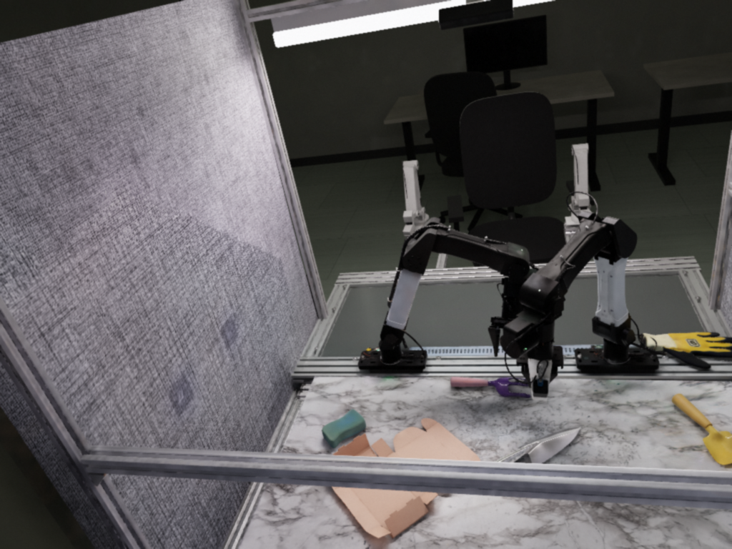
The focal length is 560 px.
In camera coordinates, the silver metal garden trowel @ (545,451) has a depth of 1.29 m.
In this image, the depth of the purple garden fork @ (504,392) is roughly 1.48 m.
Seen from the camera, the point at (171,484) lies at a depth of 1.13 m.
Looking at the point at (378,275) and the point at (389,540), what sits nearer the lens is the point at (389,540).
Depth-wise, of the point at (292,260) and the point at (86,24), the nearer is the point at (86,24).
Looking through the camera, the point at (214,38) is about 1.37 m away.
